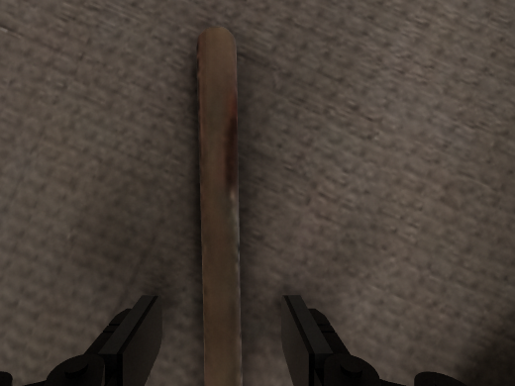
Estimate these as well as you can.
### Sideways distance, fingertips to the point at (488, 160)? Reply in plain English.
12.1 cm to the right to line up with the point at (488, 160).

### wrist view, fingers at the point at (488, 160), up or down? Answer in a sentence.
The answer is up.

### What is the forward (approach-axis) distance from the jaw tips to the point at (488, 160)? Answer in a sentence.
The point at (488, 160) is 1.9 cm ahead.

